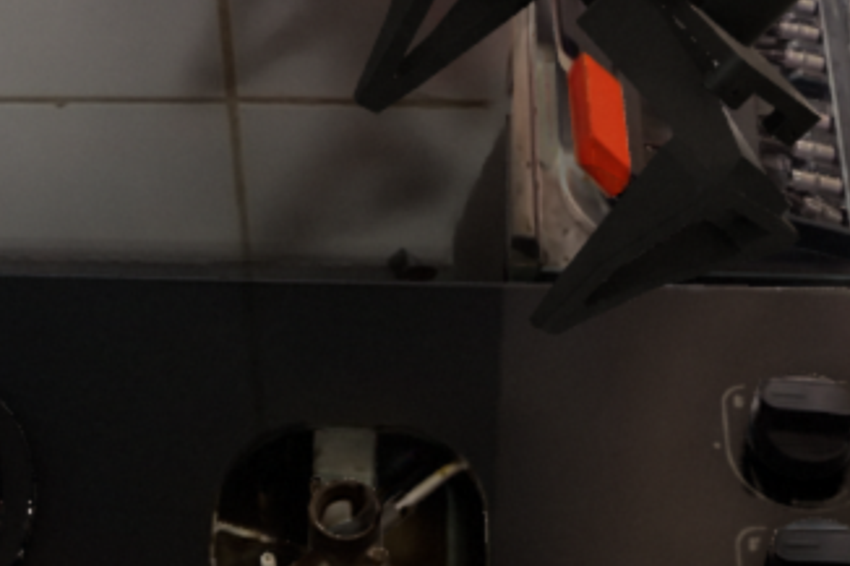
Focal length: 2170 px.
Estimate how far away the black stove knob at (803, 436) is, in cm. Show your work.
Real span ≈ 4.2 cm
Edges: (803, 373), (803, 479)
Span in the image = 479 − 373 = 106 px
Distance = focal length × real span ÷ span in the image = 2170 × 4.2 ÷ 106 = 86.0 cm
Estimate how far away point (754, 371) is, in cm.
91.4
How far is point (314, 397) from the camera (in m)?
0.928
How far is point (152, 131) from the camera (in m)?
1.086
